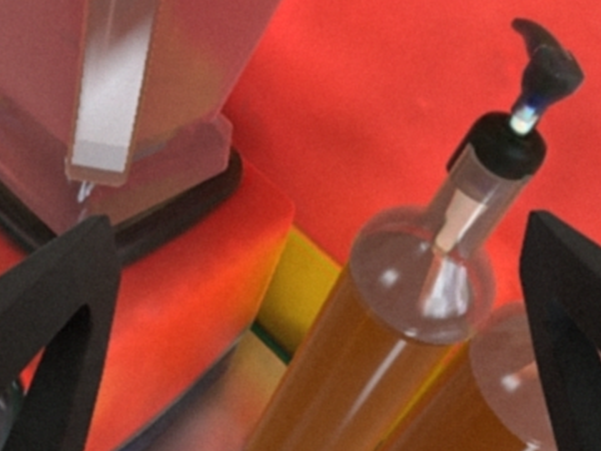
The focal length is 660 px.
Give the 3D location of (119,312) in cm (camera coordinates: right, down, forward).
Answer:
(-7.8, 3.4, 29.9)

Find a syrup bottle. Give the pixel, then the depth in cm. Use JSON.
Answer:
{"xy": [407, 320], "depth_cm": 29.6}

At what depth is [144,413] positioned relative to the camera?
367 mm

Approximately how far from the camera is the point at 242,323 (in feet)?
1.39

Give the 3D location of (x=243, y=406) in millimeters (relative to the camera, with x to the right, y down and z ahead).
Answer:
(-37, 116, 475)

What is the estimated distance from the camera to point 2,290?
86 millimetres

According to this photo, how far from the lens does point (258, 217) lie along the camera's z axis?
0.36 m

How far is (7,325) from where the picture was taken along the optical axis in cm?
8.2

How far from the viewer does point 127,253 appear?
313mm

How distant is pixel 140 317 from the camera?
304 mm

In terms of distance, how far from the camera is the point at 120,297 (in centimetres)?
30.3
